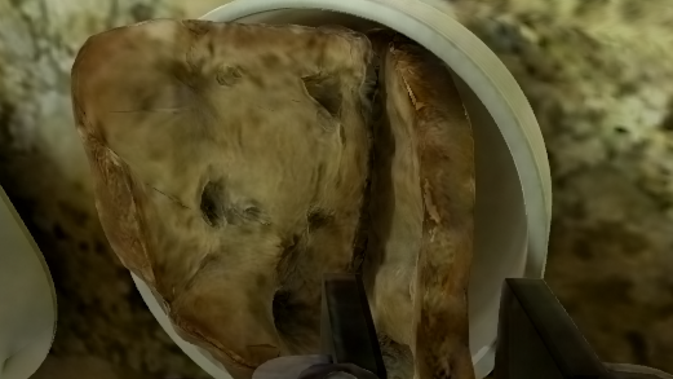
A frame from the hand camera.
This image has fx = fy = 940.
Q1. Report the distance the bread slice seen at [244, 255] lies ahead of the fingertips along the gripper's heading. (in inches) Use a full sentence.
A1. The fingertips would come level with the bread slice seen at [244, 255] after a forward move of 1.2 inches.

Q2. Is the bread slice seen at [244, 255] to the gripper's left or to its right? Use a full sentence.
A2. From the hand's current position, the bread slice seen at [244, 255] is to the left.

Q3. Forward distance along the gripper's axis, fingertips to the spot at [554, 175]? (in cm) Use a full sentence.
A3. Ignoring sideways offset, the spot at [554, 175] is ahead of the fingertips along the gripper's axis by 9.0 centimeters.

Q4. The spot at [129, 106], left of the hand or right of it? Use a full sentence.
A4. Compared with the jaws, the spot at [129, 106] is off to the left.

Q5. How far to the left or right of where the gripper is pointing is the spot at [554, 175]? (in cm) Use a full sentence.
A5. The left/right displacement of the spot at [554, 175] relative to the tool tip is 4.8 centimeters to the right.

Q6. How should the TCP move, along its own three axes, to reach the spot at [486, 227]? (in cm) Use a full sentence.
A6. Using the gripper's own axes, the move from the fingertips to the spot at [486, 227] is 3.0 centimeters to the right, 1.1 centimeters down and 8.5 centimeters forward.

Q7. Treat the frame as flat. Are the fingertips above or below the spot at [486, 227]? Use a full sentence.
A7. The fingertips appear below the spot at [486, 227] in the frame.

